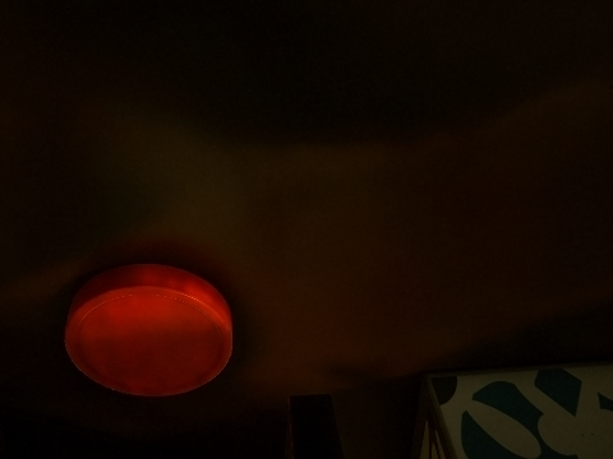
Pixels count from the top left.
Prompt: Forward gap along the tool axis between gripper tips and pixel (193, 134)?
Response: 1.4 centimeters

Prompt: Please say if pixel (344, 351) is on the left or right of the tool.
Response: Right

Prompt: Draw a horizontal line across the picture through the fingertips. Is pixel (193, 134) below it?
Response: No

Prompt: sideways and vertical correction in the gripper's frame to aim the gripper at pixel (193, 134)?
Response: 0.8 centimeters right, then 4.7 centimeters up

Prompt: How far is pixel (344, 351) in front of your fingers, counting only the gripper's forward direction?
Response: 2.5 centimeters

